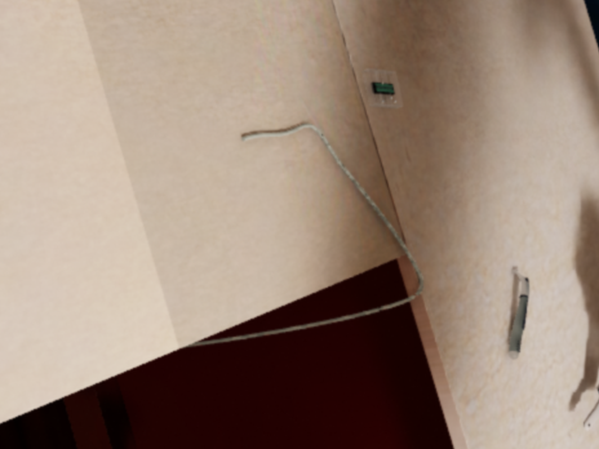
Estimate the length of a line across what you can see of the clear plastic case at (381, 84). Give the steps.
True size ~ 4.6 cm
Endpoints: (378, 69), (387, 108)
Apparent size = sqrt((387 - 378)**2 + (108 - 69)**2) = 40 px
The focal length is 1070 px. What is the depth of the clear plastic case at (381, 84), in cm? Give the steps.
Distance = focal length * true size / apparent size = 1070 * 4.6 / 40 = 123.0 cm
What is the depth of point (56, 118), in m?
0.830
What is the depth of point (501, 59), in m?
1.448
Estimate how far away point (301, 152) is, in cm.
105.8
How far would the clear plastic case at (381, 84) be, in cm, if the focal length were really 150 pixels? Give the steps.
Distance = focal length * true size / apparent size = 150 * 4.6 / 40 = 17.2 cm
